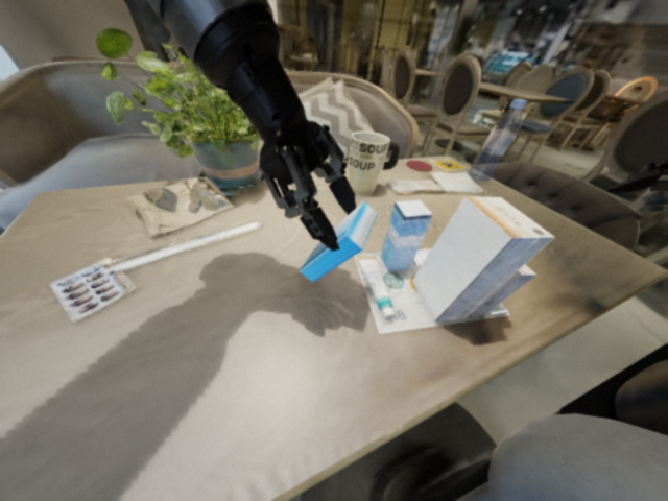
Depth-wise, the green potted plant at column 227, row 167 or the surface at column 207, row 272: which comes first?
The surface at column 207, row 272.

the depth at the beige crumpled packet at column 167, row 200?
16.2 inches.

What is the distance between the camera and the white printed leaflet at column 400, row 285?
13.8 inches.

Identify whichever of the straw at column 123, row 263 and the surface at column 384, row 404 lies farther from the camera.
The straw at column 123, row 263.

